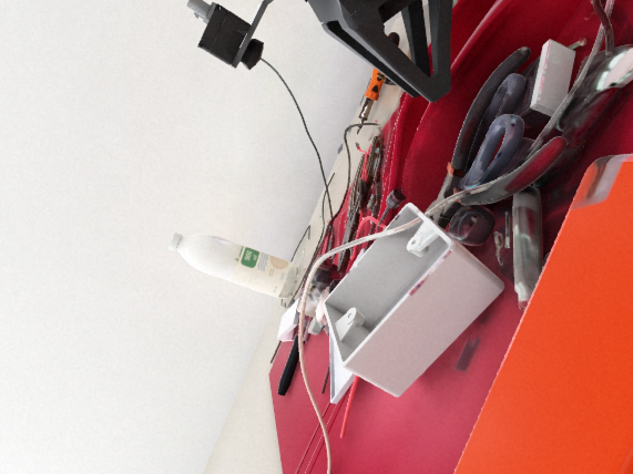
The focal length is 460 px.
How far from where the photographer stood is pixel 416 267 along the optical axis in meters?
0.33

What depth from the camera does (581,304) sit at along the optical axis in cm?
16.5

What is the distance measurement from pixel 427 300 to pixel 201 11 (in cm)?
20.2

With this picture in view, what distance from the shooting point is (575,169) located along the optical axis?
9.38 inches

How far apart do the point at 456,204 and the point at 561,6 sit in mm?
143

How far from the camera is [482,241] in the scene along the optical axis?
295 millimetres

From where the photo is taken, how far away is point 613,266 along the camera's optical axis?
0.517 feet

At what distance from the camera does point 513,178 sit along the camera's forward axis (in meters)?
0.24

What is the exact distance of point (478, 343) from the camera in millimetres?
264

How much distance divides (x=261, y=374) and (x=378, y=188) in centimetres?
59.2

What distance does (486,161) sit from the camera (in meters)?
0.30

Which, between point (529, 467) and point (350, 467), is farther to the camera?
point (350, 467)

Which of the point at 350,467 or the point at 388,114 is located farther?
the point at 388,114

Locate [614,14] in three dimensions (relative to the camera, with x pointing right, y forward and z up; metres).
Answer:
(0.167, 0.256, 0.124)

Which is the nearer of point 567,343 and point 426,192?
point 567,343

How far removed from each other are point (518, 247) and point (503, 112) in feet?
0.33

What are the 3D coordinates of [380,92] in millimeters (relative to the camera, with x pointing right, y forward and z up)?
(120, 850, 266)
